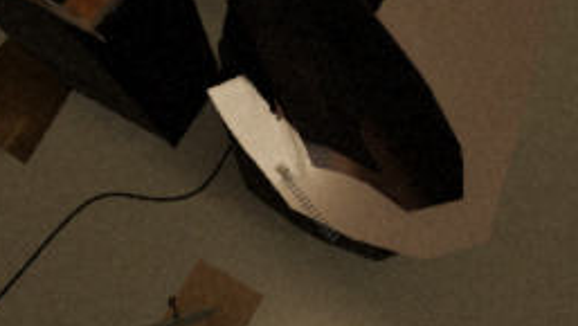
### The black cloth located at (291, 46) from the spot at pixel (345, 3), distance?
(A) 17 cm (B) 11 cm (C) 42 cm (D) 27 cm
B

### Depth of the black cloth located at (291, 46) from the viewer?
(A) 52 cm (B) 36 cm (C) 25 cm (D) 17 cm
A

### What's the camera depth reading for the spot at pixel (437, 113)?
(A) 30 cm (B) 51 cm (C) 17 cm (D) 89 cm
B

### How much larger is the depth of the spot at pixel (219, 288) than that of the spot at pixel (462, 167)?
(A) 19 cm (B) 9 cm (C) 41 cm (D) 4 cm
C

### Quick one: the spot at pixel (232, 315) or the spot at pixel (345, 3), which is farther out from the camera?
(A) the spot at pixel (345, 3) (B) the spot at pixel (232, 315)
B

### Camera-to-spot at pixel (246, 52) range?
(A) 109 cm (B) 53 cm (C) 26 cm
B

